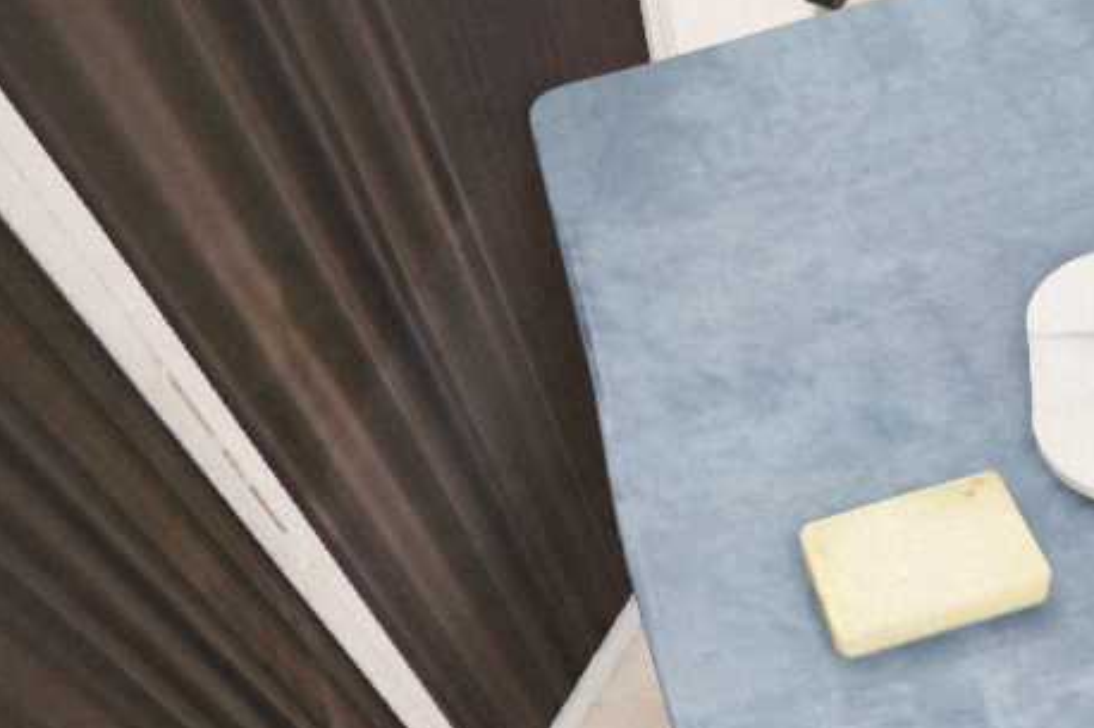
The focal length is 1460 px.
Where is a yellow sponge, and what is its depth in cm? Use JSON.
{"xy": [913, 538], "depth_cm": 77.8}
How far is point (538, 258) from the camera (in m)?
1.177
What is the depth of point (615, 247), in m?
0.976
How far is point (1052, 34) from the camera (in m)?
1.002
